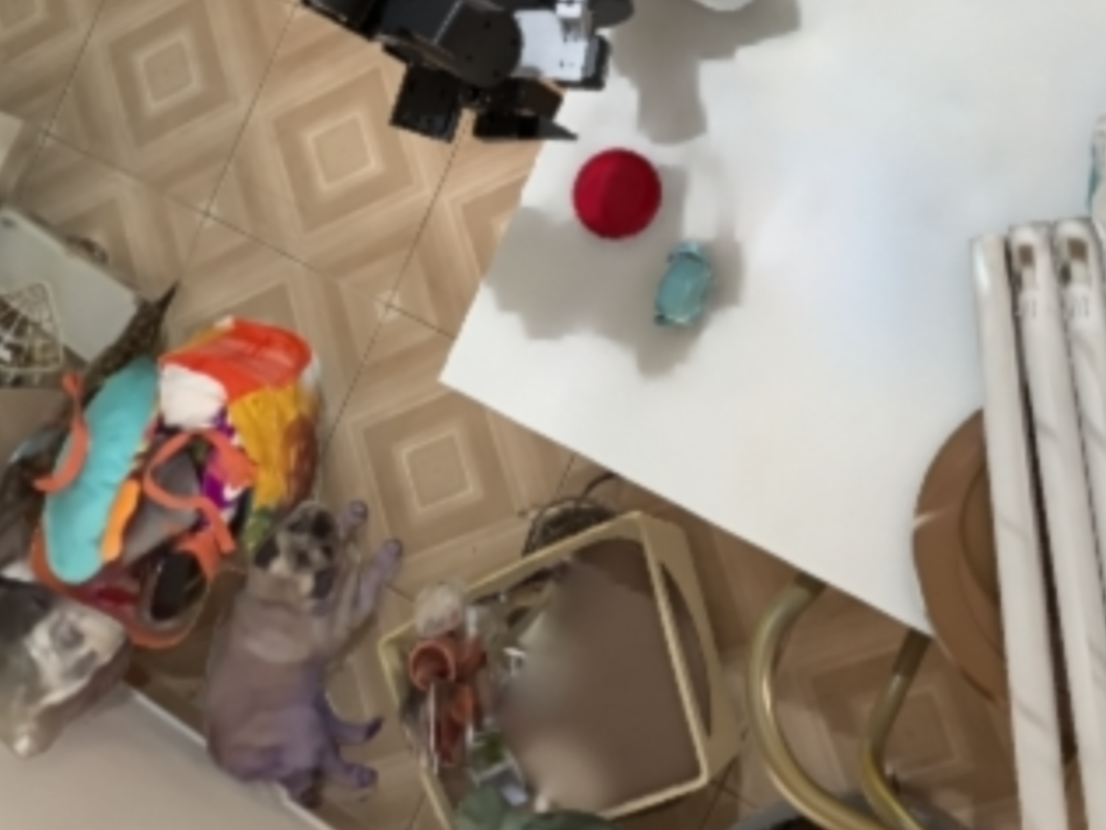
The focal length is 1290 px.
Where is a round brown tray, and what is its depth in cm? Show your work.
Location: (953, 506)
Edges: (913, 568), (997, 560)
Span in the image = sqrt((997 - 913)**2 + (568 - 560)**2) = 84 px
Actual span ~ 7.6 cm
Depth = focal length * actual span / span in the image = 1290 * 7.6 / 84 = 116.7 cm
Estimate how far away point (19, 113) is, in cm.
263.8
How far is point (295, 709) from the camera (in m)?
2.153
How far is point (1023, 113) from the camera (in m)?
1.241
